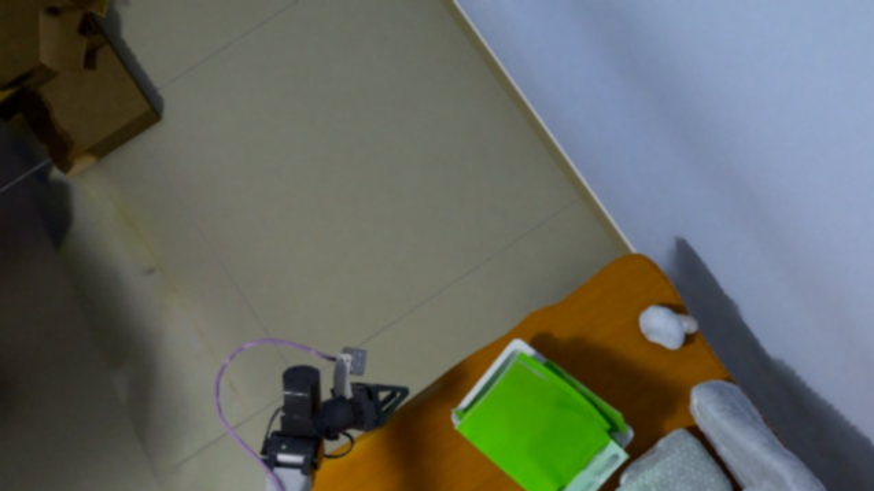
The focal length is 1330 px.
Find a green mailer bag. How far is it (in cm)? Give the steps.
Pixel: (561, 462)
Opposite edges: (487, 390), (599, 487)
Size in pixels = √((599 - 487)² + (487 - 390)²) = 148 px
Physical size ≈ 24.4 cm
Distance from the camera = focal length × physical size / size in pixels = 1330 × 24.4 / 148 = 219.3 cm
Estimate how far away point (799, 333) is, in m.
2.188
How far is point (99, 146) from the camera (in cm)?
312.6
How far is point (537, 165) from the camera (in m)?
3.167
